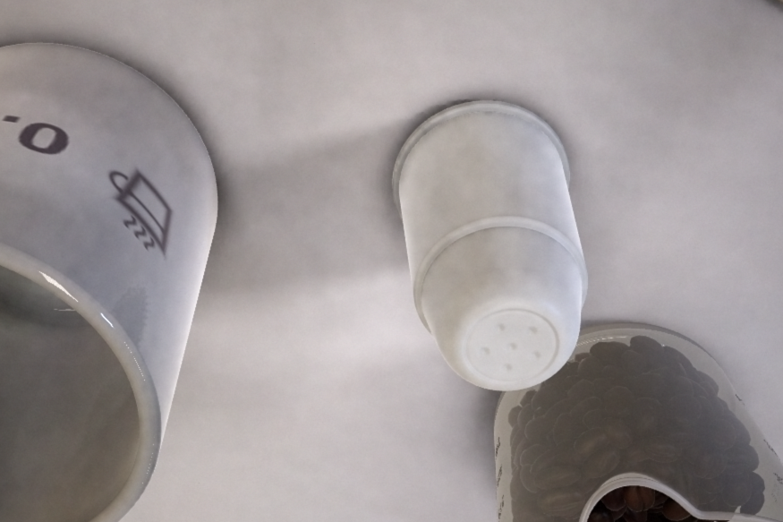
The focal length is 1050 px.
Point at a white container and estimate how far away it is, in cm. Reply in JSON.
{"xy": [483, 176], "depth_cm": 23.4}
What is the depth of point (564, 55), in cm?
25.5
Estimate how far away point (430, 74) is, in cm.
25.9
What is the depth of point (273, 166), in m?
0.27
